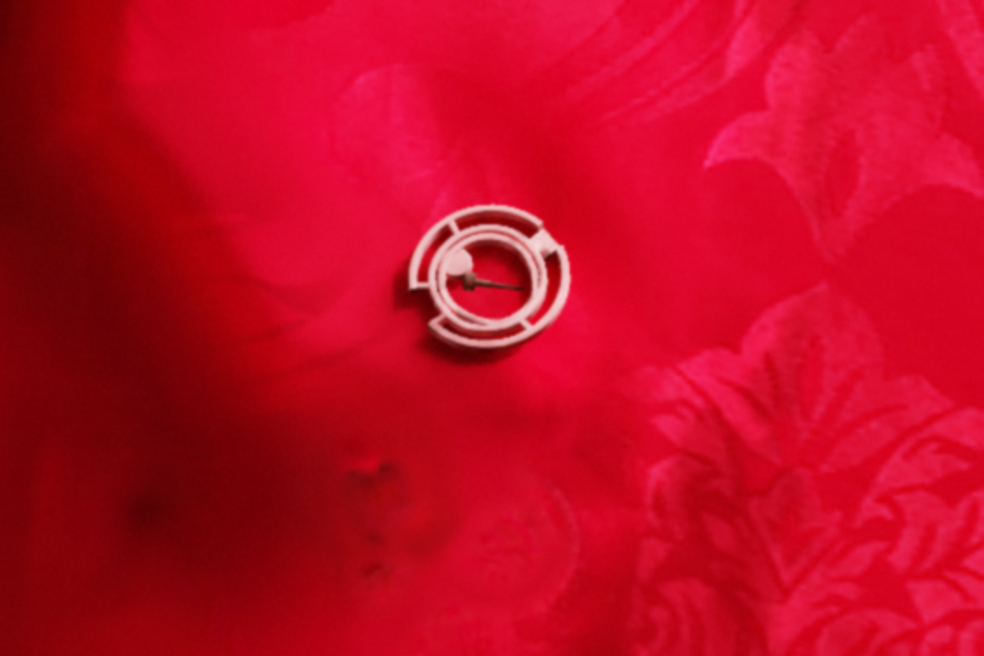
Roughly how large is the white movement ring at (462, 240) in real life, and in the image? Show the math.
Actual size ≈ 2.7 cm
Opposite edges: (434, 306), (558, 244)
Size in pixels = sqrt((558 - 434)^2 + (306 - 244)^2) = 139 px
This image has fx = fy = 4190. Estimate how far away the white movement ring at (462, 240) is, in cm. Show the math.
Distance = focal length * actual size / size in pixels = 4190 * 2.7 / 139 = 81.4 cm
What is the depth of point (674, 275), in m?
0.800
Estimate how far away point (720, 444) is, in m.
0.784
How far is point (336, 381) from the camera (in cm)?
79.7
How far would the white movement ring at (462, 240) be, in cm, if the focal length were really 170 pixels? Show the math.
Distance = focal length * actual size / size in pixels = 170 * 2.7 / 139 = 3.3 cm
